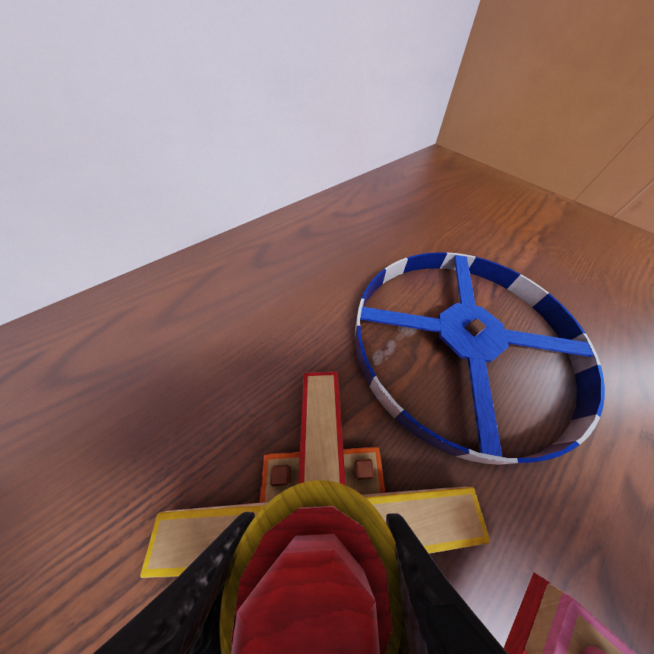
**Question:** Along the viewing direction, how far away is the red-edged wooden block at (322, 445)?
[A] 16.9 centimetres
[B] 27.1 centimetres
**Answer:** [A]

**Question:** the flywheel at (485, 337) vs the wooden toy at (291, 598), which is further away
[A] the wooden toy
[B] the flywheel
**Answer:** [B]

**Question:** The pink-bordered toy at (590, 649) is how far from the camera?
[A] 6.0 centimetres
[B] 8.6 centimetres
**Answer:** [B]

**Question:** I'm trying to tell which is farther from the camera, point (164, 424) or point (485, 637).
[A] point (485, 637)
[B] point (164, 424)
**Answer:** [B]

